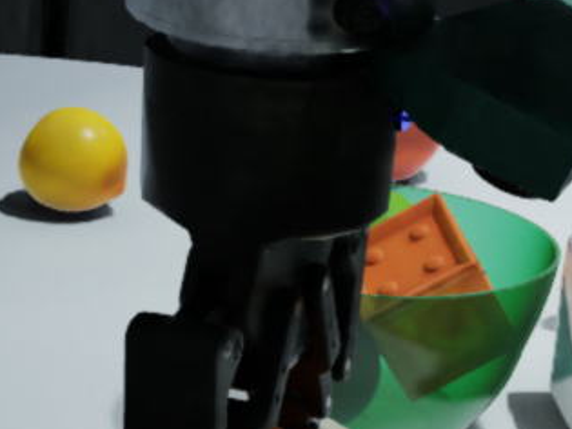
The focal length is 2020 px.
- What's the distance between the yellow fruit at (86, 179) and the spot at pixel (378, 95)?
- 535 millimeters
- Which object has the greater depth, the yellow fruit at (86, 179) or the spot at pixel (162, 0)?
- the yellow fruit at (86, 179)
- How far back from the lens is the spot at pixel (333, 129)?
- 562 millimeters
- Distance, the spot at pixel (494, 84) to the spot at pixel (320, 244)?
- 124 millimeters
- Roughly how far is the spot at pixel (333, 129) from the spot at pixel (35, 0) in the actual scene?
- 1394 millimeters
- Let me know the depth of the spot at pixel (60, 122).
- 1093 millimeters
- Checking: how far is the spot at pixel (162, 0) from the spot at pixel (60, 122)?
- 547 millimeters
